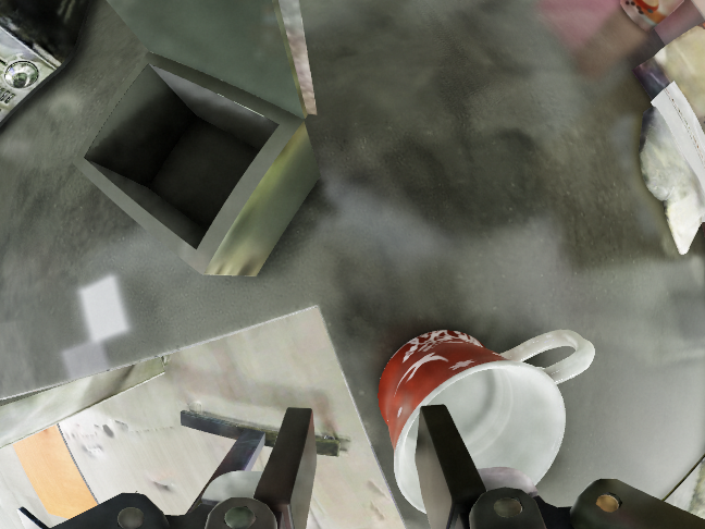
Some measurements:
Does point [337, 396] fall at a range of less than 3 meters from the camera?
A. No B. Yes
B.

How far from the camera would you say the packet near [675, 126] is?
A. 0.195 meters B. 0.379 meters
A.

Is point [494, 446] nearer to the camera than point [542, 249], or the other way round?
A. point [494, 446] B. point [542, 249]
A.

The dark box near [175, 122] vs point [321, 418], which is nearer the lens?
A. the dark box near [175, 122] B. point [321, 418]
A.

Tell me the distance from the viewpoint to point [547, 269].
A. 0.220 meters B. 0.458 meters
A.

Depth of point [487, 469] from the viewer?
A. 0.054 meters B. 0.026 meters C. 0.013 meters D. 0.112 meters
A.

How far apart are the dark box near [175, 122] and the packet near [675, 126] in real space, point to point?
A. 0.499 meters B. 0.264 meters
A.

